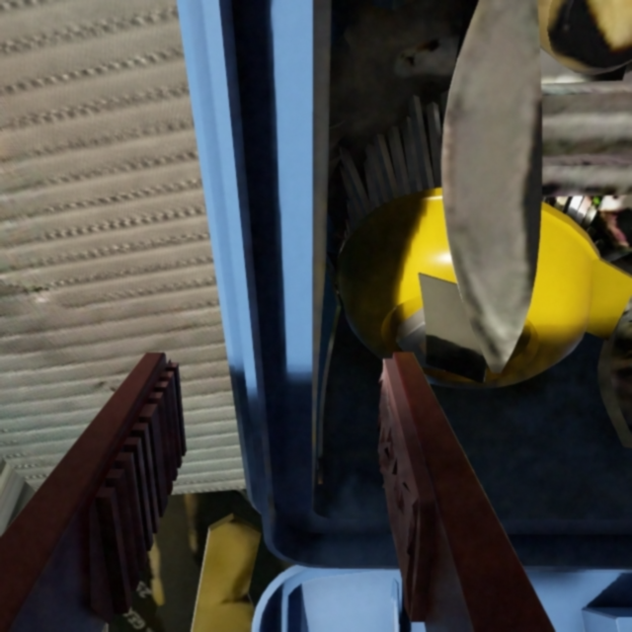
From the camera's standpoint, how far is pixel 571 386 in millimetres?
183

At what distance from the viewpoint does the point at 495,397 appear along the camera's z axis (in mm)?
180

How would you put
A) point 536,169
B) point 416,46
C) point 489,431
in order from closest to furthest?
point 536,169 → point 416,46 → point 489,431

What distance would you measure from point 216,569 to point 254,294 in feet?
1.550

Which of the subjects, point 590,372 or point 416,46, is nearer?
point 416,46

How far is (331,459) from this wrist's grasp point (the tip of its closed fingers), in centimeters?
5.3

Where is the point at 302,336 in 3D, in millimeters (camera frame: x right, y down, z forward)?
(-2, 4, 107)

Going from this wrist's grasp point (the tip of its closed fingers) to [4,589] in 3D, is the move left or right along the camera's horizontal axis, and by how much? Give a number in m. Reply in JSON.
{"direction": "left", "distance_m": 0.025}

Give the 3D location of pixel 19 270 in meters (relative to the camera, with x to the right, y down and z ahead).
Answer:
(-0.125, -0.019, 0.247)

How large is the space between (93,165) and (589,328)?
17.5 cm

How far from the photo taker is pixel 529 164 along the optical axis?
102 millimetres

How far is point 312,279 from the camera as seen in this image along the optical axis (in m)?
0.098

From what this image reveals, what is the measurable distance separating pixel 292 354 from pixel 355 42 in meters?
0.083

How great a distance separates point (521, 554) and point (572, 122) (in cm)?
10.7

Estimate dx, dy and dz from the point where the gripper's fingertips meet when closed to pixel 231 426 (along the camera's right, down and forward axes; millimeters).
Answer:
(-39, 43, 203)

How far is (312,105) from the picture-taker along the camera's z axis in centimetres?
7.8

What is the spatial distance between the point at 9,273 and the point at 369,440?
174 mm

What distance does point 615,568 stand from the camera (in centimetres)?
15.2

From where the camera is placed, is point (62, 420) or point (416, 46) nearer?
point (416, 46)

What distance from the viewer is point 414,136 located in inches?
6.26

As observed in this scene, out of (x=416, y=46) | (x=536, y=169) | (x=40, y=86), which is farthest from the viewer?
(x=40, y=86)

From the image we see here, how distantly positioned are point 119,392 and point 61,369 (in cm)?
21.3

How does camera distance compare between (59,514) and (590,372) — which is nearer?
(59,514)

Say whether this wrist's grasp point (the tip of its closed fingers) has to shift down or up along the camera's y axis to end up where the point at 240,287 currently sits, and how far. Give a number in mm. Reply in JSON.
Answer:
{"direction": "up", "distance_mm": 22}

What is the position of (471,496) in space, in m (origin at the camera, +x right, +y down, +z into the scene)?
(0.020, 0.023, 0.074)

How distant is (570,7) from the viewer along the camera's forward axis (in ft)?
0.357

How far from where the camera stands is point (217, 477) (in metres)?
0.356
